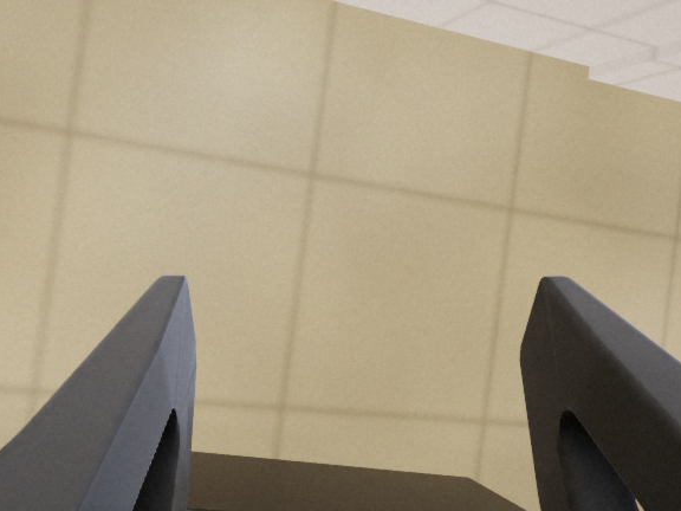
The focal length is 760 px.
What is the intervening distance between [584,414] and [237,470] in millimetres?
816

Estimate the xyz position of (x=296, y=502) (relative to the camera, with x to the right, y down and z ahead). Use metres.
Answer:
(-0.045, 0.250, 0.768)

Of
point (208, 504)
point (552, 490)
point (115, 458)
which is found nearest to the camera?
point (115, 458)

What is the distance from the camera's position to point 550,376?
0.276 feet

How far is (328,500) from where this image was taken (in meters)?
0.795

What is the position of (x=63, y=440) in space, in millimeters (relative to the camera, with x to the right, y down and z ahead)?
(-20, 13, 54)

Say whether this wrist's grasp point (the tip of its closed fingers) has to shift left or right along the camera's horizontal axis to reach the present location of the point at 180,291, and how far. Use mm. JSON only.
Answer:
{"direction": "left", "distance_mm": 20}

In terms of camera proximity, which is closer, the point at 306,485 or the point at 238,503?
the point at 238,503

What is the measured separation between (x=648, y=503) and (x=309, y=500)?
29.83 inches

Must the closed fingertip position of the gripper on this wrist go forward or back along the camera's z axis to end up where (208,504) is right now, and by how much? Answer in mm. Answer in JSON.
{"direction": "forward", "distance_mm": 616}

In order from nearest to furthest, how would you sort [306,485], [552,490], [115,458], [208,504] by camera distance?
[115,458], [552,490], [208,504], [306,485]

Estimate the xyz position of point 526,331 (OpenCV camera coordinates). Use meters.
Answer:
(0.022, 0.009, 0.093)

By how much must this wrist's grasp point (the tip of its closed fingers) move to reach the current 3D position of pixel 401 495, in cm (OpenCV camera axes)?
(6.7, 26.8, 78.5)

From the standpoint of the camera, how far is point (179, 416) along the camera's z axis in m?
0.080

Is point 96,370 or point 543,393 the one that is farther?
point 543,393

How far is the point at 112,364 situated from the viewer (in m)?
0.064

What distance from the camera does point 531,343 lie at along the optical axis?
9.1 centimetres

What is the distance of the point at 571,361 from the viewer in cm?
7.8

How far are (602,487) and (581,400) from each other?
0.011m

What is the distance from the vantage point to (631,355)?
68 millimetres

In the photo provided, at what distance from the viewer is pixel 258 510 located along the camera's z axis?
718 millimetres

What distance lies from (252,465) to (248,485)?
8.5 cm

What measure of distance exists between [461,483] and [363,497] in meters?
0.208

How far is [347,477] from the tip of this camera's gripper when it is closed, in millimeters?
858

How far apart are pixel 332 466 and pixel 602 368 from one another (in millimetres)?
916

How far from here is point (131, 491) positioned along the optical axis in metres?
0.061
